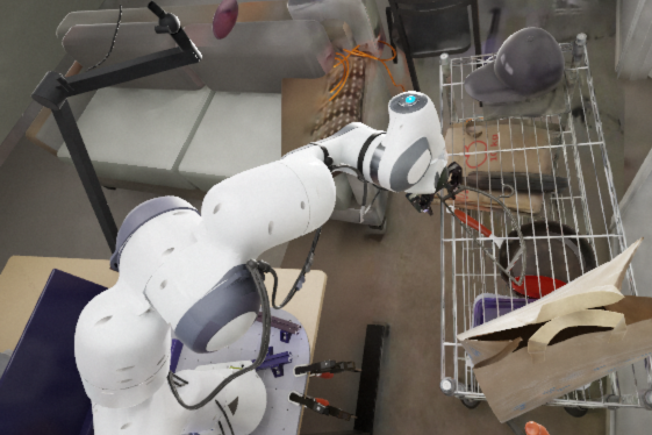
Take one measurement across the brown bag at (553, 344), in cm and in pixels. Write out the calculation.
Actual size: about 25.5 cm
Edge pixels: (478, 385), (646, 296)
Size in pixels = sqrt((646 - 478)^2 + (385 - 296)^2) = 190 px
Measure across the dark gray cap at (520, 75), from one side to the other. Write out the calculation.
Actual size: about 15.8 cm
Edge pixels: (498, 52), (540, 97)
Size in pixels = sqrt((540 - 498)^2 + (97 - 52)^2) = 62 px
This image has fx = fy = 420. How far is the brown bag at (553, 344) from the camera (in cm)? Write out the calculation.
Depth = focal length * actual size / size in pixels = 420 * 25.5 / 190 = 56.4 cm
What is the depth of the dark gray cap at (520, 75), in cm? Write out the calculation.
Depth = focal length * actual size / size in pixels = 420 * 15.8 / 62 = 107.0 cm
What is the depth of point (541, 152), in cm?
135.0
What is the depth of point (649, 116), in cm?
207.0
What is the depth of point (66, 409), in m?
0.927
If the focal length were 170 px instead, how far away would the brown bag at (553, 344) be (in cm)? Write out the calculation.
Depth = focal length * actual size / size in pixels = 170 * 25.5 / 190 = 22.8 cm
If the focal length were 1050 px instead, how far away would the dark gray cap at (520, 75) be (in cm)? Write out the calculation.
Depth = focal length * actual size / size in pixels = 1050 * 15.8 / 62 = 267.6 cm
